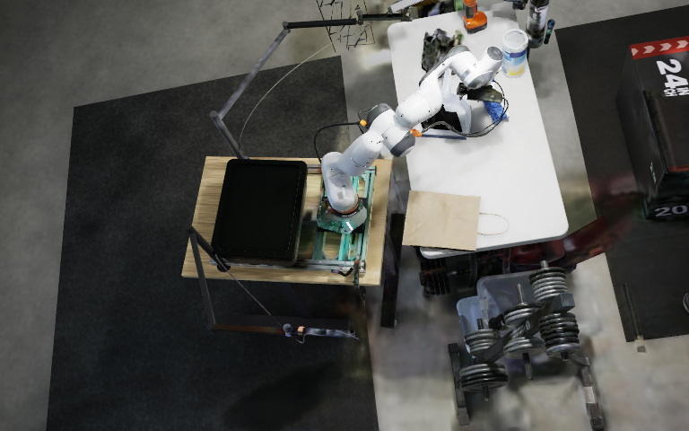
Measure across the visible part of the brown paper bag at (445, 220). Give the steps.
True size ≈ 30.1 cm
Endpoints: (405, 217), (478, 224)
Apparent size = √((478 - 405)² + (224 - 217)²) = 73 px
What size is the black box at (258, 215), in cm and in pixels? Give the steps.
True size ≈ 47.1 cm
Endpoints: (252, 263), (267, 159)
Apparent size = √((267 - 252)² + (263 - 159)²) = 105 px
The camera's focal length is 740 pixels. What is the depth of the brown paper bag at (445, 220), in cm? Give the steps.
Distance from the camera = focal length × true size / apparent size = 740 × 30.1 / 73 = 305.1 cm
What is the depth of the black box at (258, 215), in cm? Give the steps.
Distance from the camera = focal length × true size / apparent size = 740 × 47.1 / 105 = 331.9 cm
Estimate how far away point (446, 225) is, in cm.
305.0
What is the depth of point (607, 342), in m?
3.602
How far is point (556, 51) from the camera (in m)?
4.335
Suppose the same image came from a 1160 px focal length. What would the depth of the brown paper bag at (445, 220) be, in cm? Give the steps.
Distance from the camera = focal length × true size / apparent size = 1160 × 30.1 / 73 = 478.3 cm
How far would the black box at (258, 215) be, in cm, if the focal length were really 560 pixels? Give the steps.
Distance from the camera = focal length × true size / apparent size = 560 × 47.1 / 105 = 251.2 cm
